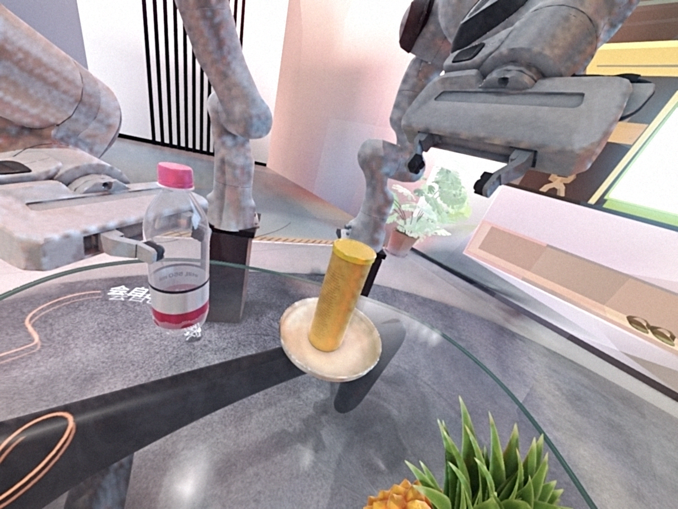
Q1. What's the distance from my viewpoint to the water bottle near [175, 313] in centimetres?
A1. 28

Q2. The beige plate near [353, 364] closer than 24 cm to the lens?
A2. No.

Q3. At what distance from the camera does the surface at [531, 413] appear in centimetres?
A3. 90

